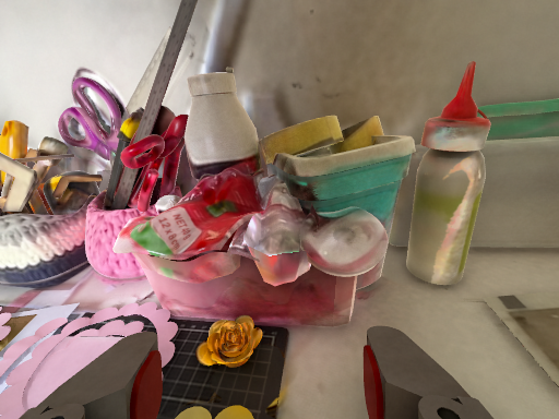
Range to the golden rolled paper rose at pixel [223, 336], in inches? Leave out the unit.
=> 7.3
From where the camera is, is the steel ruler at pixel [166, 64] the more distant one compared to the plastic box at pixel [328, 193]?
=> yes
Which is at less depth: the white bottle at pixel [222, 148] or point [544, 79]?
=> white bottle at pixel [222, 148]
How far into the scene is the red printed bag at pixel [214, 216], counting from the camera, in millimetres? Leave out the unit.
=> 186
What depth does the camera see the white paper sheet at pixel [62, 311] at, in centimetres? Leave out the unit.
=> 23.9
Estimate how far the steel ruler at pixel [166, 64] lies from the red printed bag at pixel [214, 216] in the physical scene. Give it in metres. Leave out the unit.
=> 0.153
